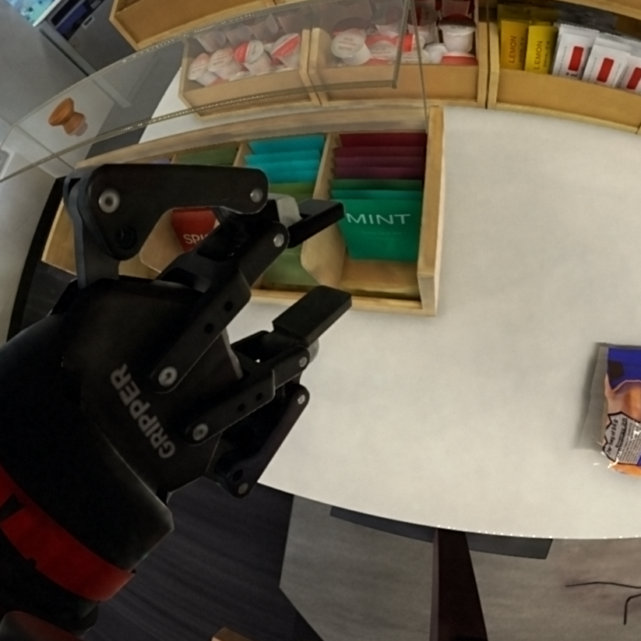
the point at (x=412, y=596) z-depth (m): 0.936
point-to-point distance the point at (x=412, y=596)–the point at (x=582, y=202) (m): 1.232
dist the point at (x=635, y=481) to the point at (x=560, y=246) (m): 0.198
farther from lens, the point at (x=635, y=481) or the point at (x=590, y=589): point at (x=590, y=589)
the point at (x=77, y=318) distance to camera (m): 0.076
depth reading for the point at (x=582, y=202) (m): 0.235
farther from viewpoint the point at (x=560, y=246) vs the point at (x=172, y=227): point at (x=172, y=227)
